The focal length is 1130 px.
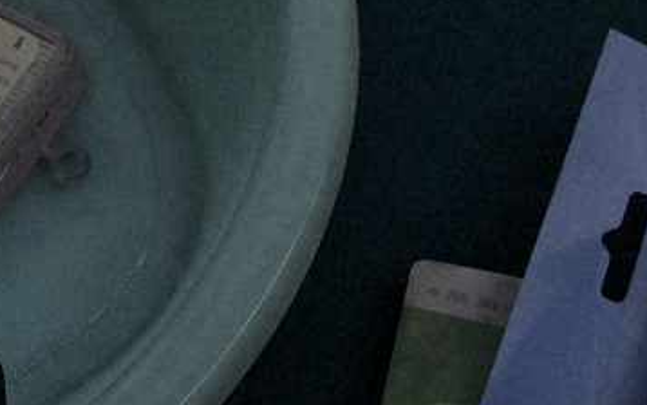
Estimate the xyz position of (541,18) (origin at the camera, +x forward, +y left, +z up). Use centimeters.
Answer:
(34.8, -6.8, 5.7)

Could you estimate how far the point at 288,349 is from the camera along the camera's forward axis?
0.312 meters

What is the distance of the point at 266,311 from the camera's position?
0.755 ft

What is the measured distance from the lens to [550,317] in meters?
0.276

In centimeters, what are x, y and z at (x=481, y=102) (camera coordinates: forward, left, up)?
(33.8, -4.8, 3.0)

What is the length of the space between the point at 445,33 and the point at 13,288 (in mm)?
147

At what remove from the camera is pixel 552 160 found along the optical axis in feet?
1.088

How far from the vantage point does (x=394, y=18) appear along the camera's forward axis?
348mm

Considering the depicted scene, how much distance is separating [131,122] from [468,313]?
11.4 centimetres

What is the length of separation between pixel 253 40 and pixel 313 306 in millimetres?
80

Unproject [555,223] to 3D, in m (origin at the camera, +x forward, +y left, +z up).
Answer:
(0.281, -0.058, -0.005)

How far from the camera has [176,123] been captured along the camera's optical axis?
33.1 cm

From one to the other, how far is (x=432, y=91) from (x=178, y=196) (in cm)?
8.2

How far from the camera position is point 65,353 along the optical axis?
30.8 cm

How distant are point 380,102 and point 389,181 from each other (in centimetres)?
2.6

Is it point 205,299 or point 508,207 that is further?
point 508,207

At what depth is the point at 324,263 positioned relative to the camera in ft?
1.052

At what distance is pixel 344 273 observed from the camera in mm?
320

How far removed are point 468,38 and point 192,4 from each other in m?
0.087
